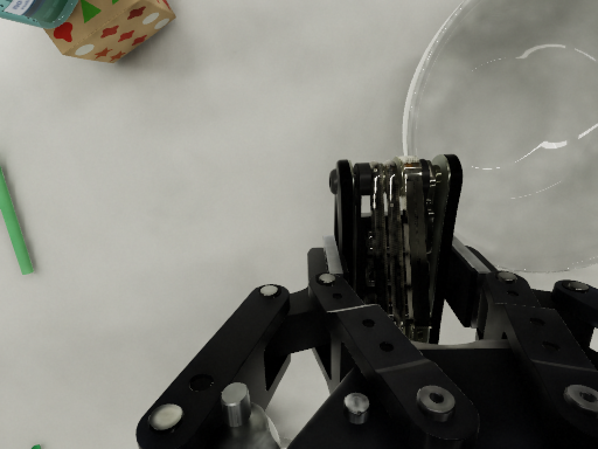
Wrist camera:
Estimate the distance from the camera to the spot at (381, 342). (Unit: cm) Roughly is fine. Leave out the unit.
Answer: 8
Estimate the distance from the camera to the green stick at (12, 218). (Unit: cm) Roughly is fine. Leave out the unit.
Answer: 28
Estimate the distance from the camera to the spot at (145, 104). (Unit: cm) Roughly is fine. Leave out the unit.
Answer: 25
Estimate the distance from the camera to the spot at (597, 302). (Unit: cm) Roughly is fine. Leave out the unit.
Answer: 10
